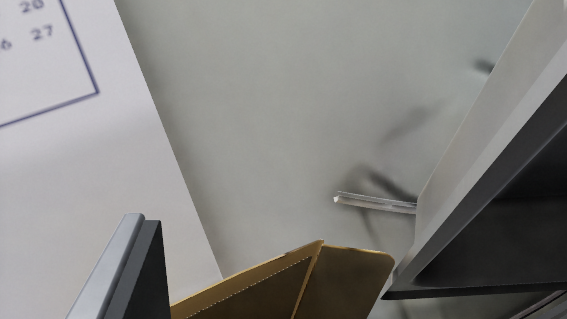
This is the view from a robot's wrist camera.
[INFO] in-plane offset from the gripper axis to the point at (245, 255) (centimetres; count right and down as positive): [-6.9, 22.0]
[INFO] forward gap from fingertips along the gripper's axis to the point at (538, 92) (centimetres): 3.5
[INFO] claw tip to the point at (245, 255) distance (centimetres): 42.0
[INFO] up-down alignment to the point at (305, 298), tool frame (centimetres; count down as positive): 19.4
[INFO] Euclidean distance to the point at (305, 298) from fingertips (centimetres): 32.7
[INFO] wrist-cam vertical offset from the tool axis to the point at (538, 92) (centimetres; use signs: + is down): -2.6
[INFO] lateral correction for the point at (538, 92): right
